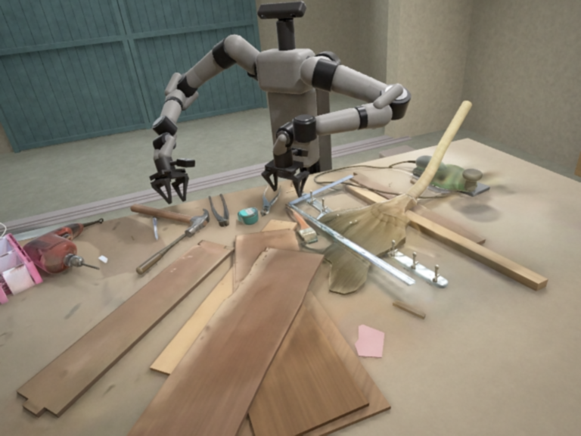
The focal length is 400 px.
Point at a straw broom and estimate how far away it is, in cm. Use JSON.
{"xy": [359, 225], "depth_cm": 112.8}
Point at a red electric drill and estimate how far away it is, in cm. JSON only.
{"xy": [55, 258], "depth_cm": 107.9}
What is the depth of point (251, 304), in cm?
89.8
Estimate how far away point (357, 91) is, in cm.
116.9
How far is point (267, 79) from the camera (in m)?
1.386
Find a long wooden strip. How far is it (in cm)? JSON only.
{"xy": [498, 260], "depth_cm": 96.4}
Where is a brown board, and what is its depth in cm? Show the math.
Location: (302, 360)
Endpoints: (248, 411), (337, 353)
Size in pixels = √((337 − 248)² + (411 − 353)²) = 106 px
Actual size ≈ 19.6 cm
Distance = focal length × actual size / size in pixels = 400 × 19.6 / 106 = 74.0 cm
